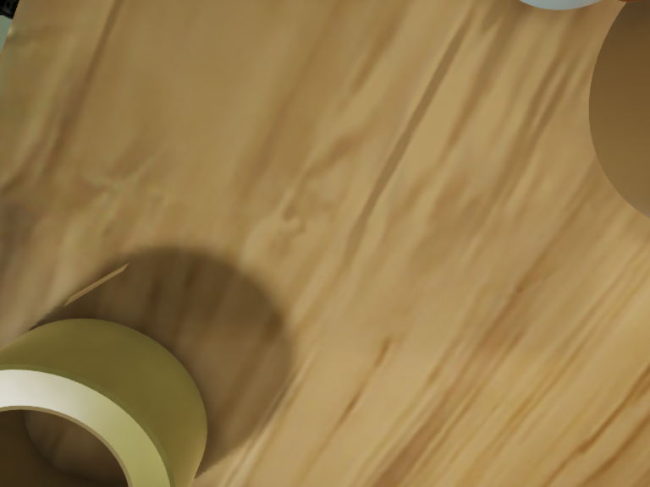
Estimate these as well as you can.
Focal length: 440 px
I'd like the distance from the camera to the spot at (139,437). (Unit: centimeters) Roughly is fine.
17 centimeters
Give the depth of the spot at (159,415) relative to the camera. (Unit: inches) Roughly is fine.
7 inches
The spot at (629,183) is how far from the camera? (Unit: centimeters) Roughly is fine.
12 centimeters
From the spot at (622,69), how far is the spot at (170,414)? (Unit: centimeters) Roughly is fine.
20 centimeters
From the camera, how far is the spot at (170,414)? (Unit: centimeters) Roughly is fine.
19 centimeters
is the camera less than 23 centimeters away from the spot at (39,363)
yes
